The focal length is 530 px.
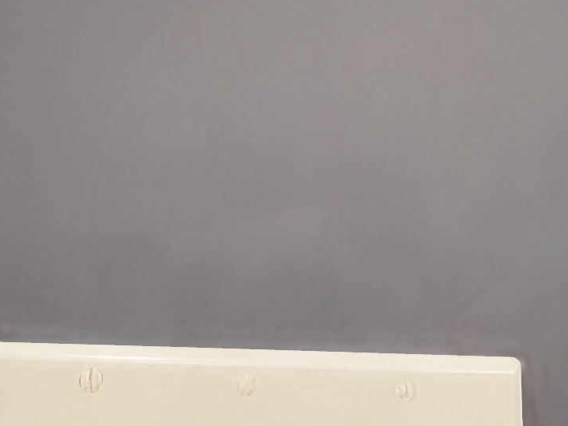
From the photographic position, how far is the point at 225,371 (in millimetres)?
160

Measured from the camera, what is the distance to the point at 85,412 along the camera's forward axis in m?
0.16

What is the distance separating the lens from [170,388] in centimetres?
16.2

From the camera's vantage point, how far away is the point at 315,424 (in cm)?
15.6

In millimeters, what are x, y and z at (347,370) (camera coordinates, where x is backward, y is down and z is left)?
(-156, 46, -19)

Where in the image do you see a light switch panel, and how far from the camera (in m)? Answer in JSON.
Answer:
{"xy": [468, 391], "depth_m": 0.151}

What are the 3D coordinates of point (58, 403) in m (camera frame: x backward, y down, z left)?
(-0.166, 0.056, 0.066)

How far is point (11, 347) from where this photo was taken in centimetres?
17.2

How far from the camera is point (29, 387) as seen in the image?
0.549 ft

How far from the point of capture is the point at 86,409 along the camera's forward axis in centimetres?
16.4

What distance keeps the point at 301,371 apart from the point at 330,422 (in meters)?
0.02

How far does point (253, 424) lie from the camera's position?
0.518ft

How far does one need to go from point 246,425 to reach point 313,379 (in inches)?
0.92

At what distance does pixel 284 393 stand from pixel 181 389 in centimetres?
3.0

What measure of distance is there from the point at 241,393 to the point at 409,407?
49 millimetres
